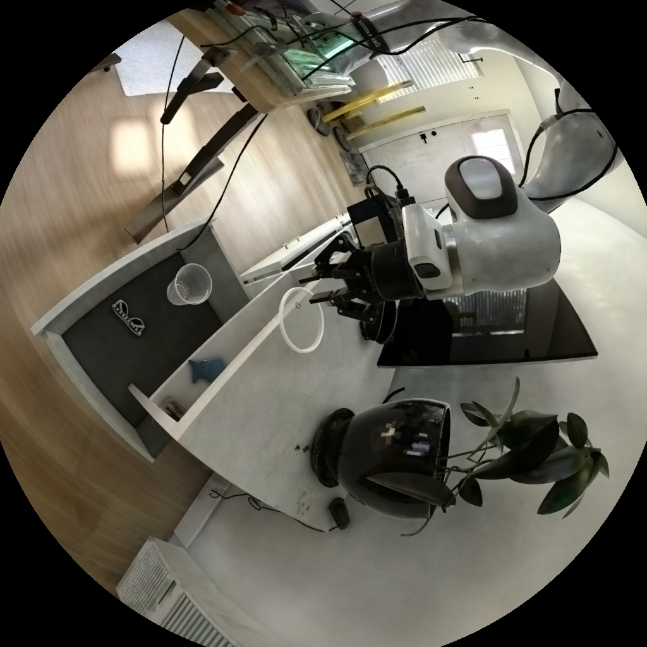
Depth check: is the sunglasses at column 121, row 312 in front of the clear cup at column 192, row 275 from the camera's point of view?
yes

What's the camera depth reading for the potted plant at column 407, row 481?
23.8 centimetres

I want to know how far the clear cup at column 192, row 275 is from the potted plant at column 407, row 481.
73.2 centimetres

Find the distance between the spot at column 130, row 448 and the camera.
54.0 centimetres

